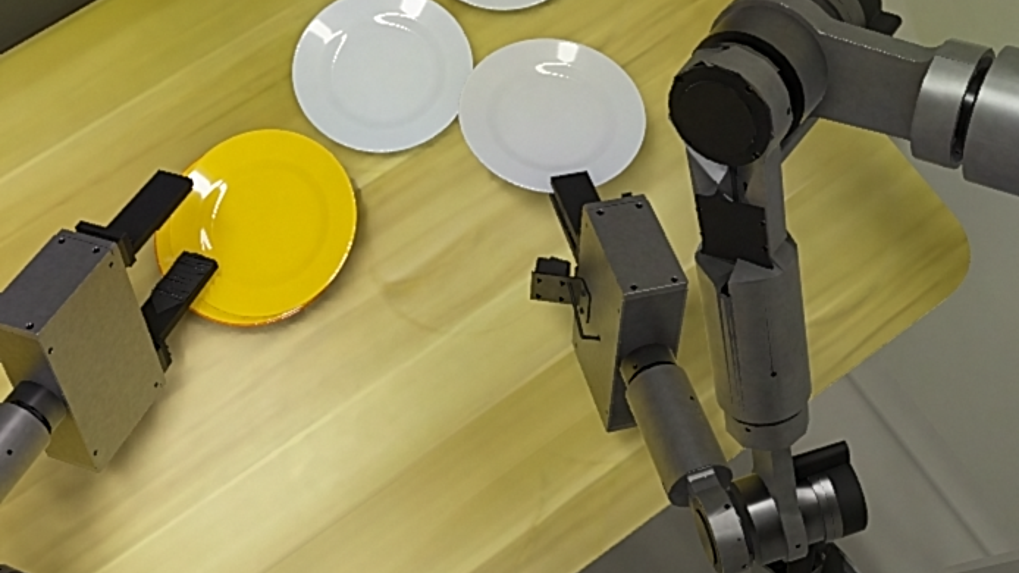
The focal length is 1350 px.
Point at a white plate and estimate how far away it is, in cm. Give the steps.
Location: (539, 125)
Endpoints: (461, 126), (642, 102)
Apparent size = √((642 - 461)² + (126 - 102)²) = 183 px
True size ≈ 14.3 cm
Depth = focal length · true size / apparent size = 1350 · 14.3 / 183 = 105.5 cm
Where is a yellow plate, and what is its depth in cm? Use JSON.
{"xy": [245, 206], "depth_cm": 103.2}
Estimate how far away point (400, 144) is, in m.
1.062
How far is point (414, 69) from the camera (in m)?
1.094
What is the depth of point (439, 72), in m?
1.092
